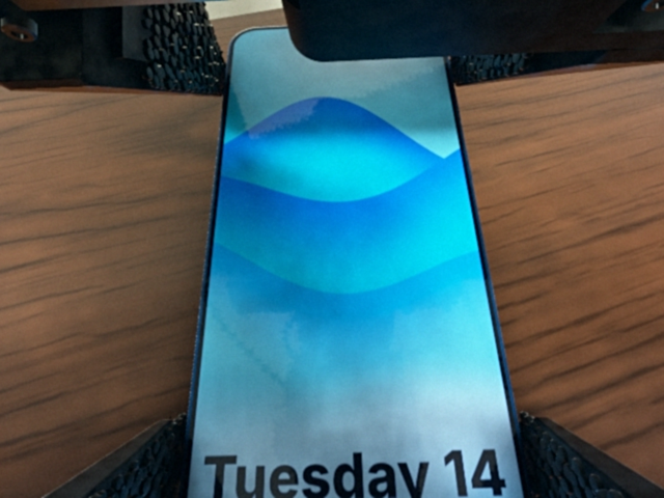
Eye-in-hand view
- Is pixel column 203, row 469 nearer the camera than pixel column 81, row 407, or is it the reverse?
- Looks like pixel column 203, row 469.
- What's the camera's distance to pixel column 209, row 396? Roughly is fine.
- Estimated at 10 centimetres.
- depth of pixel column 236, row 253
Roughly is fine.
- 11 centimetres.
- What's the depth of pixel column 147, row 390 in this frame? Roughly is fine.
- Around 12 centimetres.
- Work out how far pixel column 423, row 266 is from the camera's viewpoint. Roughly is fine.
- 11 centimetres from the camera.
- Pixel column 209, row 396 is how far from pixel column 329, row 154? Roughly is fine.
- They're about 7 centimetres apart.
- I'd like to know the distance between pixel column 236, row 253 and pixel column 147, row 390. Roughly is fine.
- 5 centimetres
